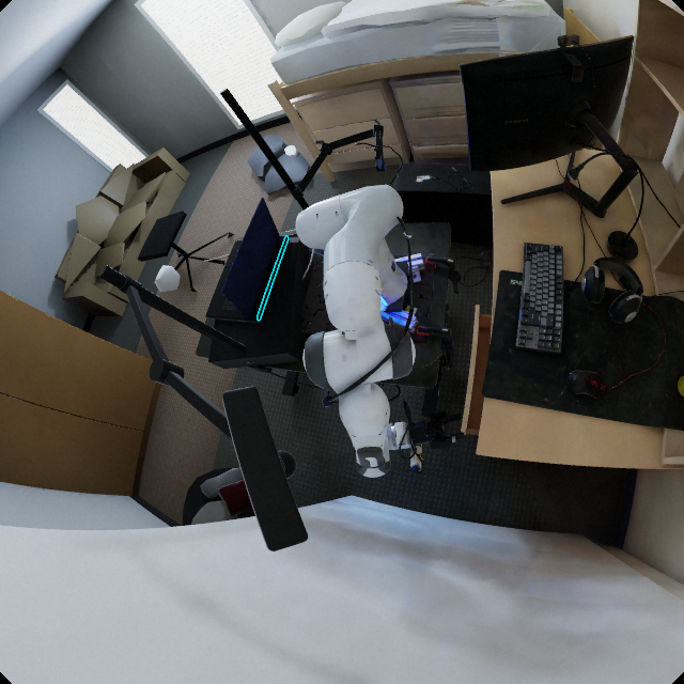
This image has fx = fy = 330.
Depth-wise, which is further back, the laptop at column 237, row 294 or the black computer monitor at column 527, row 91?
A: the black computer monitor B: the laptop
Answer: B
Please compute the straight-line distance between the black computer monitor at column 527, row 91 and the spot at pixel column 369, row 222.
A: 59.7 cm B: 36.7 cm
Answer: A
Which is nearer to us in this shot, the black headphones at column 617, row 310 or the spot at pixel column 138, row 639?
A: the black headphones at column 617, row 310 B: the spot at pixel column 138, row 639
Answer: B
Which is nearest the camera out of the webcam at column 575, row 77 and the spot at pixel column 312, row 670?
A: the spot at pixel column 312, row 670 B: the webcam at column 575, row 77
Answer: A
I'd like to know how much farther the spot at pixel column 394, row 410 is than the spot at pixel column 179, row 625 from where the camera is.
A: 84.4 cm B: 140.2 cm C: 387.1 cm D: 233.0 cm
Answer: B
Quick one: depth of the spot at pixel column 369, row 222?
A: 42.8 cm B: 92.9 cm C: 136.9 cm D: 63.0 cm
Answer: D
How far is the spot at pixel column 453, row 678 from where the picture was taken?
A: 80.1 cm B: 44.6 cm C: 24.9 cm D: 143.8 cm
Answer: C
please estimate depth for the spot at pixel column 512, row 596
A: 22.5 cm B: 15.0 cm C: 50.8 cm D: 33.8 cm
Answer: C
